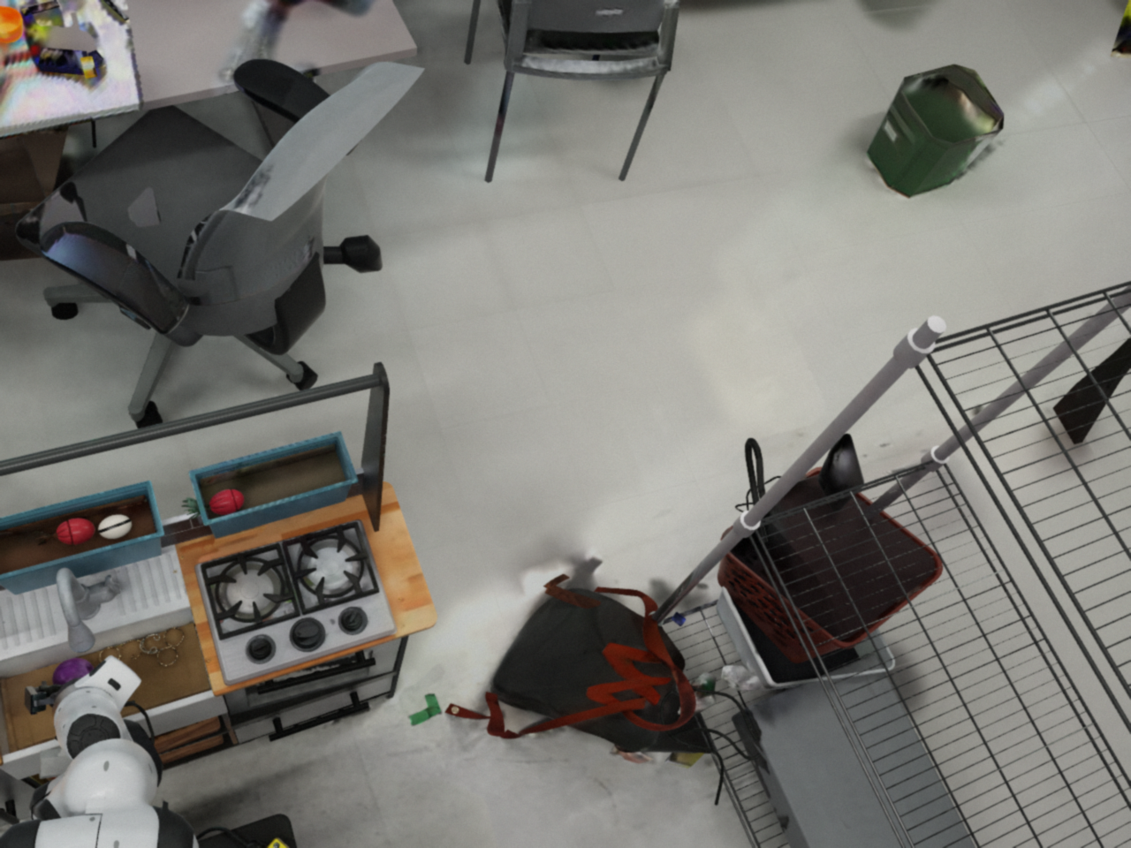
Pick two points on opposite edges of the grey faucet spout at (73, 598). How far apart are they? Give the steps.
True size ≈ 13.3 cm
Endpoints: (67, 568), (84, 651)
Size in pixels = √((84 − 67)² + (651 − 568)²) = 85 px
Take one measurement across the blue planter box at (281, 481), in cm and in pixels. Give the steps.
True size ≈ 25.9 cm
Endpoints: (197, 506), (351, 461)
Size in pixels = √((351 − 197)² + (506 − 461)²) = 160 px
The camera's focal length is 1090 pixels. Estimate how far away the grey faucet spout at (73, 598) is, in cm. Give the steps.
Distance = focal length × true size / size in pixels = 1090 × 13.3 / 85 = 170.6 cm
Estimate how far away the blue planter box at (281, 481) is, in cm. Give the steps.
Distance = focal length × true size / size in pixels = 1090 × 25.9 / 160 = 176.4 cm
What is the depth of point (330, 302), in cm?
284.9
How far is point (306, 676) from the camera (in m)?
1.908
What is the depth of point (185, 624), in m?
1.946
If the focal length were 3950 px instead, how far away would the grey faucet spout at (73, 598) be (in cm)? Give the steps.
Distance = focal length × true size / size in pixels = 3950 × 13.3 / 85 = 618.1 cm
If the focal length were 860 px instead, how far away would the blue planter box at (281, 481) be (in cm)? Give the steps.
Distance = focal length × true size / size in pixels = 860 × 25.9 / 160 = 139.2 cm
